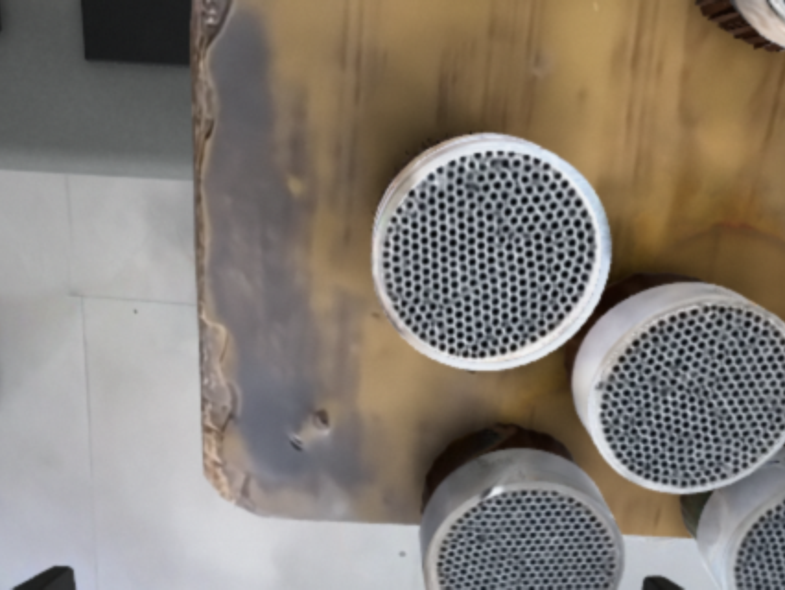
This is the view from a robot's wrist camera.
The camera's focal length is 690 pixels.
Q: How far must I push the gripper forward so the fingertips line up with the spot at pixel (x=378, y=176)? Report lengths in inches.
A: About 7.8 inches, forward only.
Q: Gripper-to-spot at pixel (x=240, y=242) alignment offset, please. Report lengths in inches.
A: It needs 2.1 inches to the left and 0.4 inches up.
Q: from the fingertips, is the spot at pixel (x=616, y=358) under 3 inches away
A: Nope
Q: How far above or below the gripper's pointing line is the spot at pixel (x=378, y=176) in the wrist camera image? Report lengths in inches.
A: Target offset 1.5 inches up.
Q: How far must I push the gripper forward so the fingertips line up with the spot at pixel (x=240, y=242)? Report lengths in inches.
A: The spot at pixel (x=240, y=242): 7.8 inches.
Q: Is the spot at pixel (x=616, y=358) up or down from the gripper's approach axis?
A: In the tool frame, pointing straight at the spot at pixel (x=616, y=358) requires the gripper to move down.
